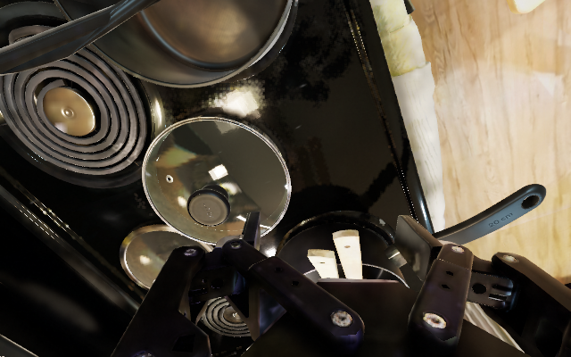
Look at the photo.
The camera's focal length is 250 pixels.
The gripper's vertical error to the wooden spoon at <326, 269>, expressed in its own frame, is 10.5 cm down.
The along-axis distance from the fingertips to the wooden spoon at <326, 269> works out to 9.2 cm.
The glass lid at <230, 180> sits 18.5 cm from the gripper's fingertips.
